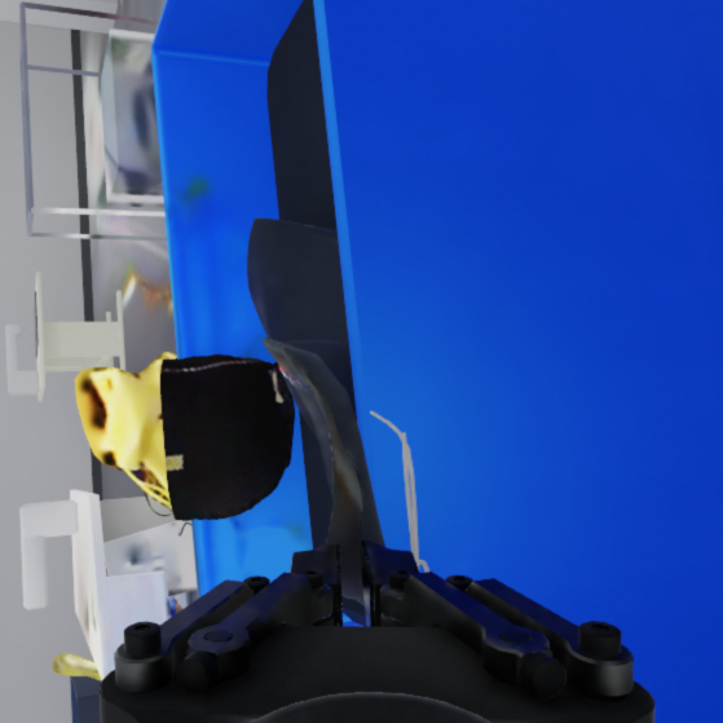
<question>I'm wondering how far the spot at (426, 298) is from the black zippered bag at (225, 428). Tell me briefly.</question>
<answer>Around 377 millimetres, point to point.</answer>
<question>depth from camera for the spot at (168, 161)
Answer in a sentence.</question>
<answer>It's 817 millimetres away.</answer>
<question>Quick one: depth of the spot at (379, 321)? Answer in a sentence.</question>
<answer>I'd say 399 millimetres.</answer>
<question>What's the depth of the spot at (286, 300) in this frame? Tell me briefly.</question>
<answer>621 millimetres from the camera.</answer>
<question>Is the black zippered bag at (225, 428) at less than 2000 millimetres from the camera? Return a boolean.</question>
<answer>True</answer>
